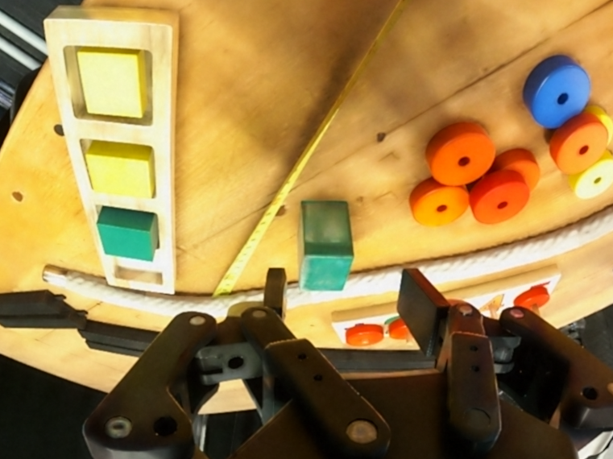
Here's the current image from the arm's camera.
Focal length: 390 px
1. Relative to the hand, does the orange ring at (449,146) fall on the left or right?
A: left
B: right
B: right
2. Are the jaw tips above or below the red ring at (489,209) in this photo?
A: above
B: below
B: below
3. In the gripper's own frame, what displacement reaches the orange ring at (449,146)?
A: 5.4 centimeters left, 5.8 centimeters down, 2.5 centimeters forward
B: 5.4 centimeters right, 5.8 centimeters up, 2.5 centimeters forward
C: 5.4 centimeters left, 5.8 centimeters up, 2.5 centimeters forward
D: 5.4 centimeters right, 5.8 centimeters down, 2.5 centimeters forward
B: 5.4 centimeters right, 5.8 centimeters up, 2.5 centimeters forward
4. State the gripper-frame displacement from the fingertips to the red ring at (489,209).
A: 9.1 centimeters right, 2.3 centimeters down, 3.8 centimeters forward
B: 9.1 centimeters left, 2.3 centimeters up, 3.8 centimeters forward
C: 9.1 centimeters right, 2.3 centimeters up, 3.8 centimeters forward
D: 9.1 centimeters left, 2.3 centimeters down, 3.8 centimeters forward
C: 9.1 centimeters right, 2.3 centimeters up, 3.8 centimeters forward
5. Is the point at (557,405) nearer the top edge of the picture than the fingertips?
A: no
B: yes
A: no
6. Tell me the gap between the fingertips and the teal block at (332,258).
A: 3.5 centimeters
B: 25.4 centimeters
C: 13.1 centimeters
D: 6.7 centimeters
A: 3.5 centimeters
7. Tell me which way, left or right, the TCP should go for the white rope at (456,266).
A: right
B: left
A: right
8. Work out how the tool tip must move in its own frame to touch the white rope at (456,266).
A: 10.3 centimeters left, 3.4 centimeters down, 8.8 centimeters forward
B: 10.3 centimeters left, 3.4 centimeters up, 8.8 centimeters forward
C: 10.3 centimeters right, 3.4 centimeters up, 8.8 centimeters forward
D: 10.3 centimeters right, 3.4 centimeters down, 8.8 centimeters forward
D: 10.3 centimeters right, 3.4 centimeters down, 8.8 centimeters forward
